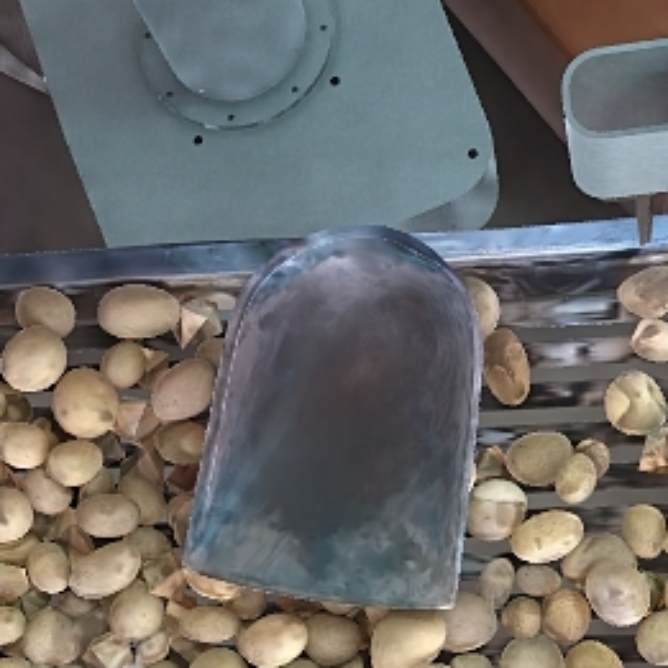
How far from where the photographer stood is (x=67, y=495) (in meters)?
0.85

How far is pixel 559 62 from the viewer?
154.7 cm

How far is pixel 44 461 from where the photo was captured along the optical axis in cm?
87.0

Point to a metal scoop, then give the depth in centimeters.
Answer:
[305, 464], 81.4 centimeters

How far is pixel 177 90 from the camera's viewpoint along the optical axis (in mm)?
1553

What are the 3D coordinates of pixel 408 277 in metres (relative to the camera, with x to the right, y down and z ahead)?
(0.052, -0.037, 0.821)

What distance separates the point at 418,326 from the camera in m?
0.83

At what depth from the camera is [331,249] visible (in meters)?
0.82

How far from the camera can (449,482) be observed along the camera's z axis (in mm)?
773

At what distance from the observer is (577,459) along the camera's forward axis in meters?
0.77

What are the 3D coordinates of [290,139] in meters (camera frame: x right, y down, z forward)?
(-0.051, -0.237, 1.517)
